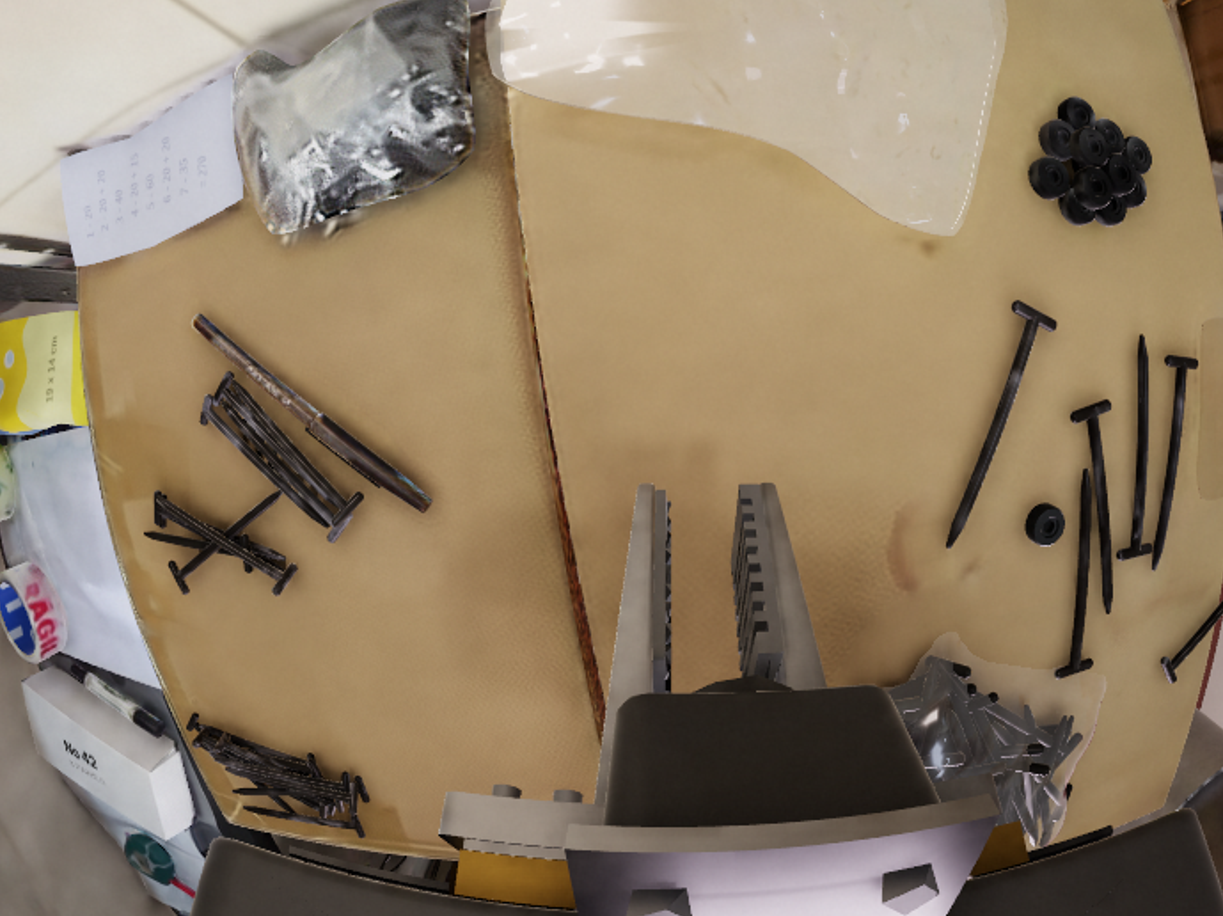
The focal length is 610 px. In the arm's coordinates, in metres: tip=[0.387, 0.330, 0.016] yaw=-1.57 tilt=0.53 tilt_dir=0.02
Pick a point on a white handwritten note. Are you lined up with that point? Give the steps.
White handwritten note: at (121, 180)
Spot straight below the gripper: (694, 459)
Error right in the picture ≈ -0.308 m
Error up in the picture ≈ 0.142 m
Picture right, in the arm's axes = (cos(yaw), sin(yaw)) = (cos(-1.57), sin(-1.57)) = (0.001, -1.000)
Picture up, in the arm's axes = (-sin(yaw), cos(yaw)) = (1.000, 0.001)
Move = error right × picture right + error up × picture up = -0.308 × (0.001, -1.000) + 0.142 × (1.000, 0.001) = (0.142, 0.308) m
New position = tip + move = (0.387, 0.330) + (0.142, 0.308) = (0.529, 0.638) m
Distance to move = √(0.142² + 0.308²) = 0.339 m
Lined up (within 0.02 m)? 0.339 ≥ 0.02, so no
